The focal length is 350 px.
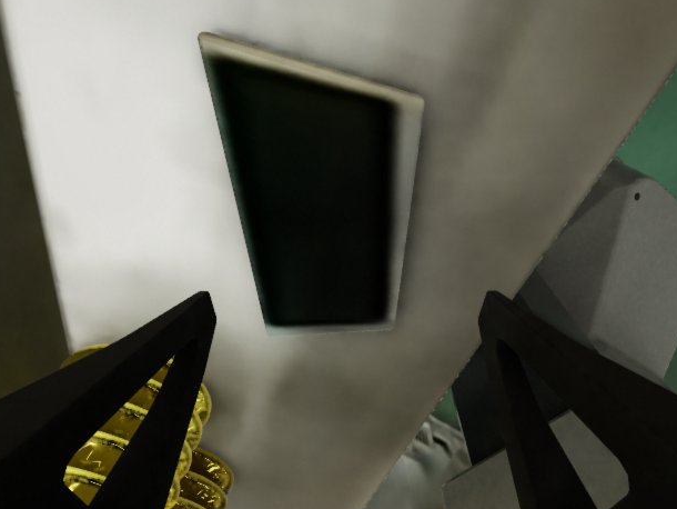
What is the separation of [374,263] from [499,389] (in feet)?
0.28

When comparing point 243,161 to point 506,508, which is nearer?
point 243,161

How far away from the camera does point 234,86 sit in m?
0.13

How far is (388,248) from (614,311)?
1.576ft

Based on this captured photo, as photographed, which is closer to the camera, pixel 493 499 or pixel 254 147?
pixel 254 147

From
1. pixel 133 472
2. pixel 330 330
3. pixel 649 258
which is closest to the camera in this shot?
pixel 133 472

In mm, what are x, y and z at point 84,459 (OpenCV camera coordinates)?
(-128, 103, 178)

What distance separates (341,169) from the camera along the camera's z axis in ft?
0.49

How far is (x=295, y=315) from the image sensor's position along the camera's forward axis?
7.66 inches

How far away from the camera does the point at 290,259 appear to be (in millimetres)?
175

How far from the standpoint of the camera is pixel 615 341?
19.02 inches

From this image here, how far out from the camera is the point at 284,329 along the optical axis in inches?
7.91

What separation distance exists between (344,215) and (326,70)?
5.9cm

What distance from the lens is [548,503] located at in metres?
0.08

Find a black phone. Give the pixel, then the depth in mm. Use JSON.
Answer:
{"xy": [337, 129], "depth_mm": 140}

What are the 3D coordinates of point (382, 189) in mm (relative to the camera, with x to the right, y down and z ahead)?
(19, -29, 153)

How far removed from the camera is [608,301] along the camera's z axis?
0.47 m

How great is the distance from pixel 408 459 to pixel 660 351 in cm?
84.1
